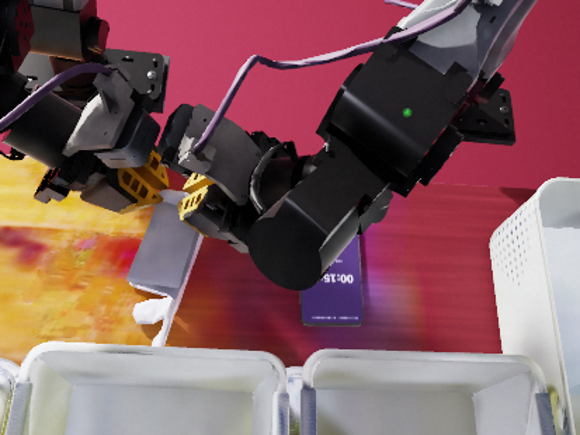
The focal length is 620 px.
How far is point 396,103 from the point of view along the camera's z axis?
40.0 cm

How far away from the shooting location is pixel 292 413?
0.669 m

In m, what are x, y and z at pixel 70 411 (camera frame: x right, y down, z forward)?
(-0.224, 0.199, 0.639)

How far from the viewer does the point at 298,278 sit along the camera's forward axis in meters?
0.412

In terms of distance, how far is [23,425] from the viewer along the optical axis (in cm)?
51.6

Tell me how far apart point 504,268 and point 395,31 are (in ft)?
1.365

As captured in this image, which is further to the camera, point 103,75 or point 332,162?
point 103,75

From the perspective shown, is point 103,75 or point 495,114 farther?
point 495,114

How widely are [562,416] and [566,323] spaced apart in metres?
0.130

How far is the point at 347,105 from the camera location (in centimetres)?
40.9

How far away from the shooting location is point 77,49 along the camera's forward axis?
0.647 metres

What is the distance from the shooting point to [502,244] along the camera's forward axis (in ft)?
2.421

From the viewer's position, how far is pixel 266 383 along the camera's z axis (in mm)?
605

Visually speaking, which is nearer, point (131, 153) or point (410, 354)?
point (131, 153)

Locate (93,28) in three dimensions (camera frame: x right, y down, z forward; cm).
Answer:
(-20.7, -19.9, 65.0)

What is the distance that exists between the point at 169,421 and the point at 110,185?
27.1cm

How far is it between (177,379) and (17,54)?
0.347m
